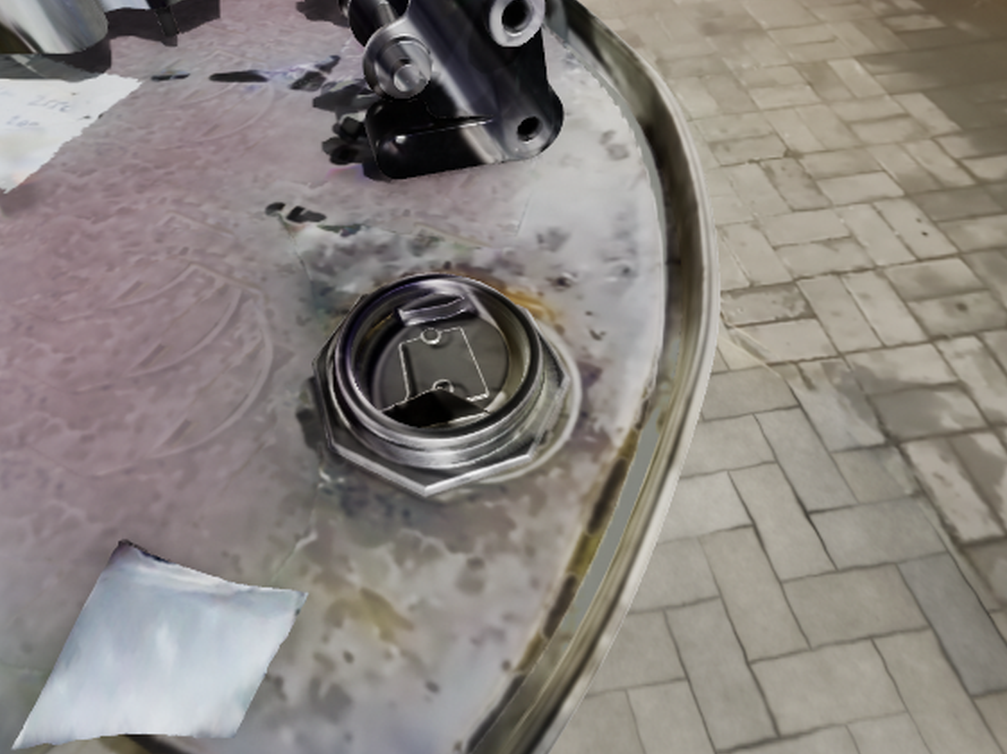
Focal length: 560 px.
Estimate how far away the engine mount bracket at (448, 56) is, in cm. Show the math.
True span: about 6.4 cm
Endpoints: (364, 72), (542, 40)
Span in pixels = sqrt((542 - 364)^2 + (72 - 40)^2) = 181 px
Distance = focal length * true span / span in pixels = 560 * 6.4 / 181 = 19.8 cm
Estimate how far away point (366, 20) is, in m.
0.212
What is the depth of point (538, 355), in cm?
16.8
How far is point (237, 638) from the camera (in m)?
0.128
